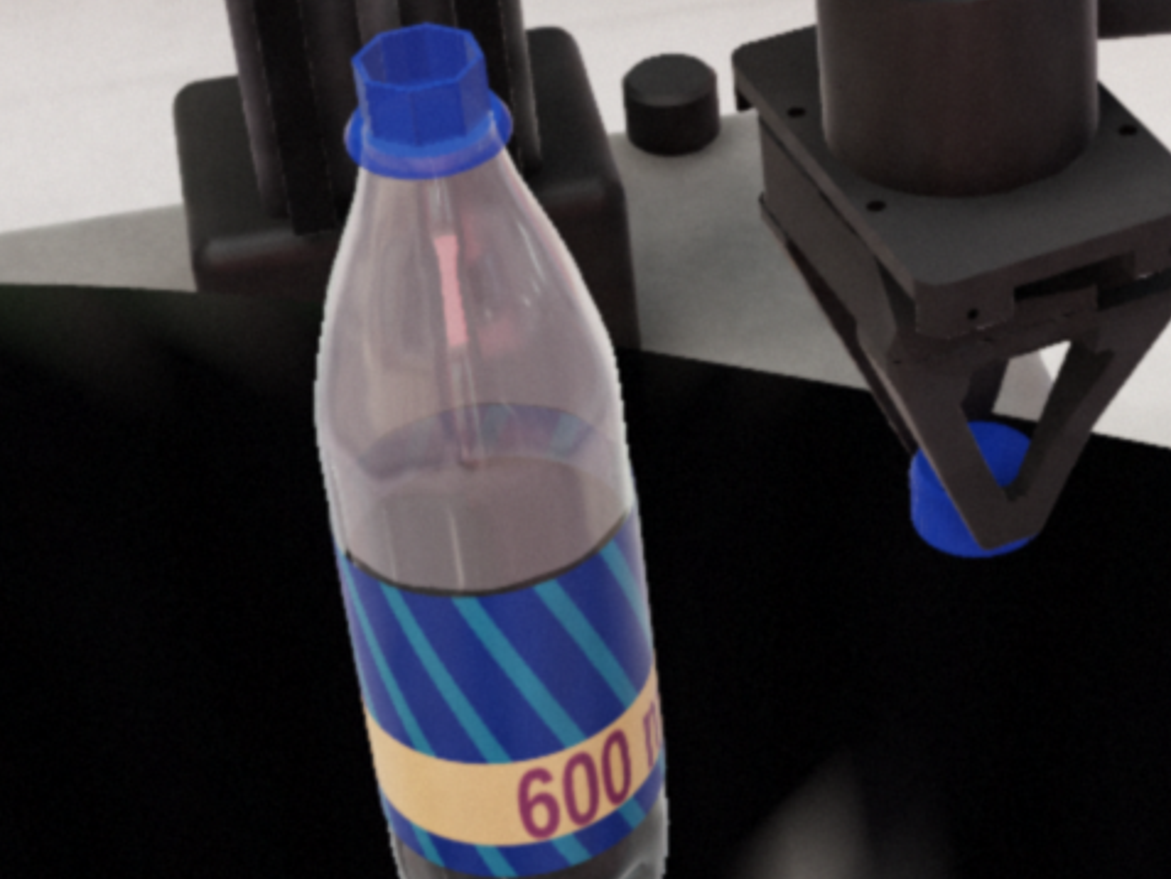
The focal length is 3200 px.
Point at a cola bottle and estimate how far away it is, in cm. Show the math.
Location: (541, 538)
Endpoints: (331, 525), (635, 479)
Apparent span = sqrt((635 - 331)^2 + (525 - 479)^2) = 307 px
Real span: about 6.2 cm
Distance = focal length * real span / apparent span = 3200 * 6.2 / 307 = 64.6 cm
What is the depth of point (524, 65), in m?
1.149
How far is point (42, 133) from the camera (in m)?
1.735
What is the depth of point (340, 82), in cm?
113.3
